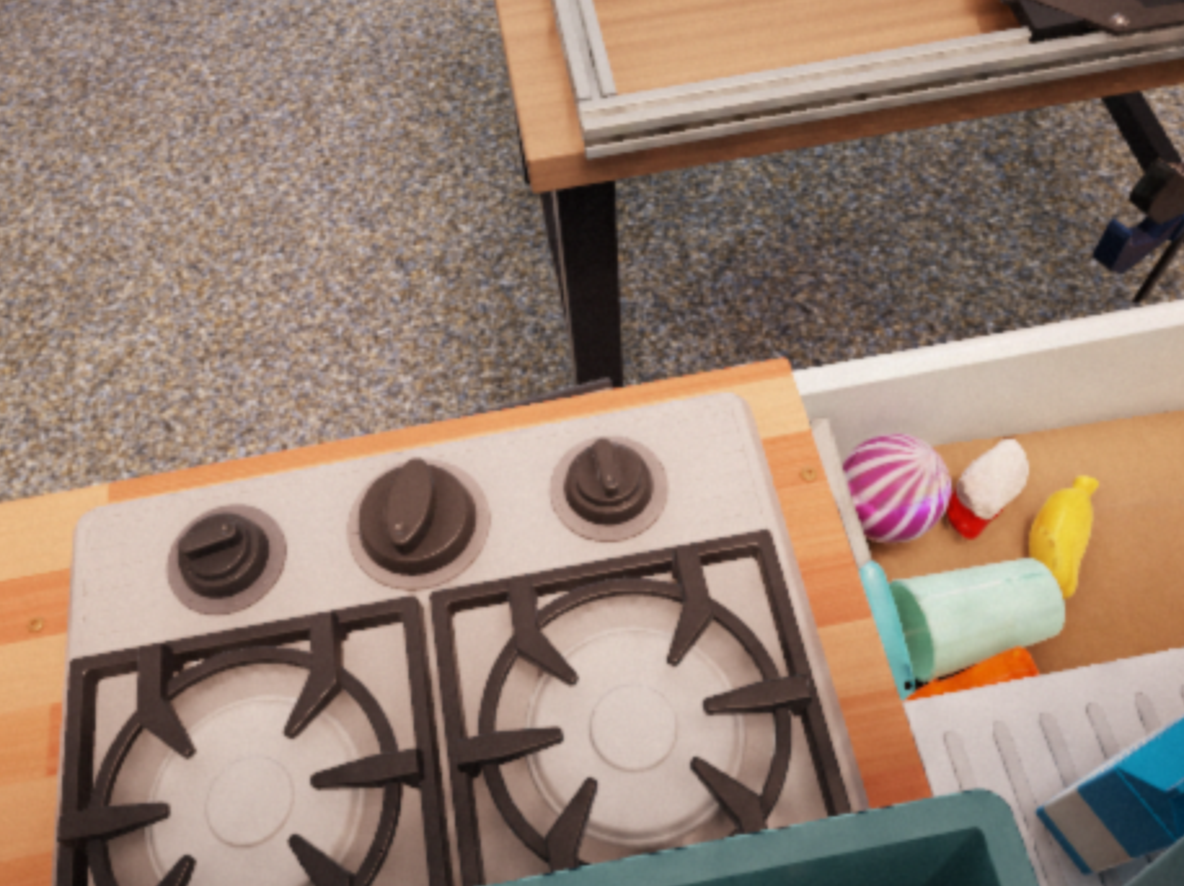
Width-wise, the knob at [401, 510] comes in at 5 centimeters.
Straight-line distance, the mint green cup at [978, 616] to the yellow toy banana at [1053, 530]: 7 centimeters.
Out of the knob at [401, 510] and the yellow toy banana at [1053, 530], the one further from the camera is the yellow toy banana.
